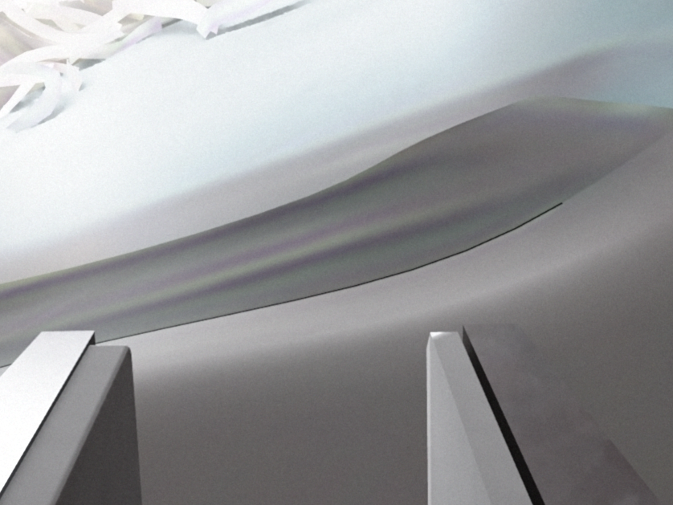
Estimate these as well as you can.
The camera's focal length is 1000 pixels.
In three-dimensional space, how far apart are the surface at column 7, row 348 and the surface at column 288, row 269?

About 10.1 centimetres apart.

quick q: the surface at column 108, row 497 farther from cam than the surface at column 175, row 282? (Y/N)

N.

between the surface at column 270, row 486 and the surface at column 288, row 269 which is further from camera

The surface at column 288, row 269 is further away.

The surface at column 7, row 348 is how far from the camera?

It's roughly 34.2 centimetres from the lens.

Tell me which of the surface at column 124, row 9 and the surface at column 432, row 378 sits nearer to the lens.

The surface at column 432, row 378 is nearer the lens.

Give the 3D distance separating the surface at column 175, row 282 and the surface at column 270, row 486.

About 14.6 centimetres, straight-line.

